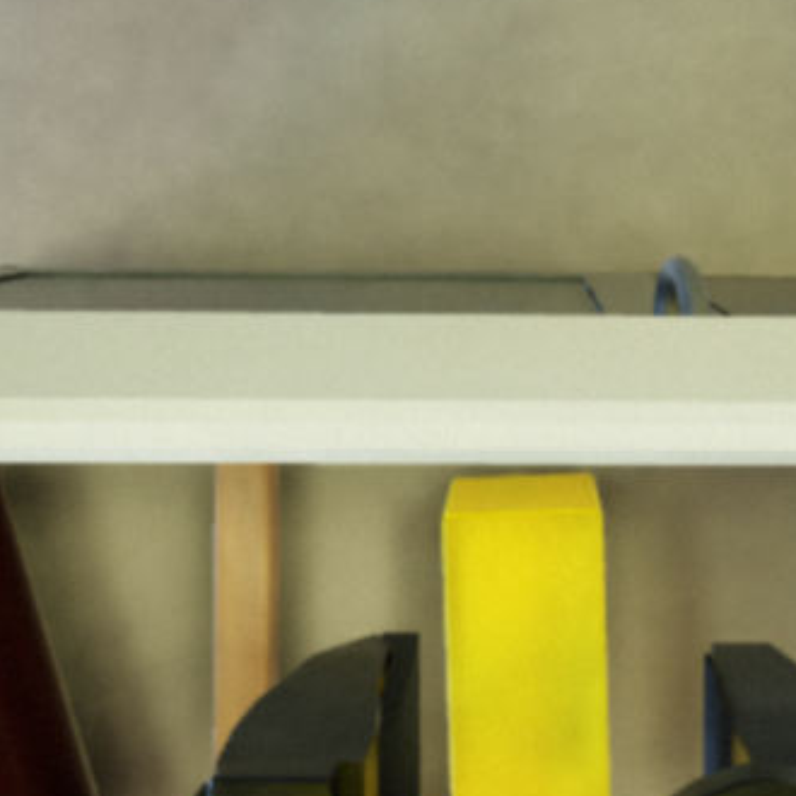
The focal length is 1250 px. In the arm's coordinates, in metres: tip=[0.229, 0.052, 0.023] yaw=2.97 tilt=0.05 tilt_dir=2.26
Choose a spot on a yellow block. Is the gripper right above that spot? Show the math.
Yellow block: pixel (546, 633)
Going straight down, the gripper lands at: (554, 622)
Error right in the picture ≈ -0.002 m
Error up in the picture ≈ -0.001 m
Picture right, in the arm's axes = (cos(yaw), sin(yaw)) = (cos(2.97), sin(2.97)) = (-0.985, 0.171)
Picture up, in the arm's axes = (-sin(yaw), cos(yaw)) = (-0.171, -0.985)
Move = error right × picture right + error up × picture up = -0.002 × (-0.985, 0.171) + (-0.001) × (-0.171, -0.985) = (0.002, 0.001) m
Target = tip + move = (0.229, 0.052) + (0.002, 0.001) = (0.231, 0.053) m
Distance to move = √(0.002² + 0.001²) = 0.002 m
Lined up (within 0.02 m)? 0.002 < 0.02, so yes
